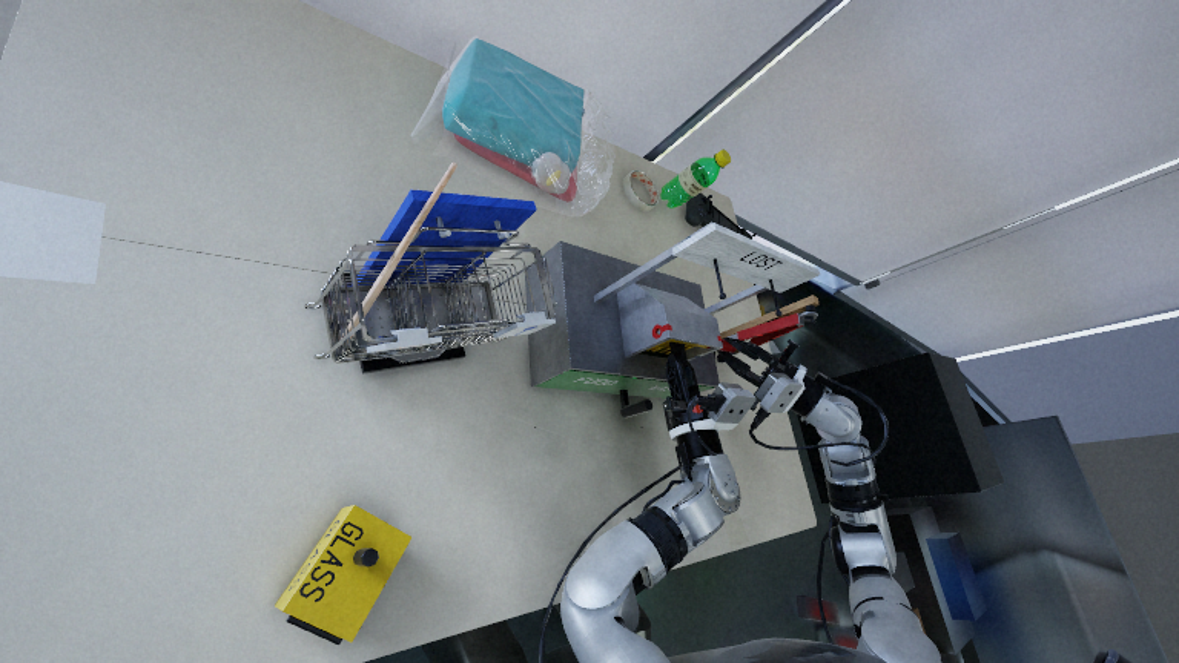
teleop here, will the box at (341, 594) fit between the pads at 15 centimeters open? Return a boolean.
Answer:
True
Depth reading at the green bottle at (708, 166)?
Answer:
Approx. 94.5 centimeters.
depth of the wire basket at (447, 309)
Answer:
Approx. 58.0 centimeters.
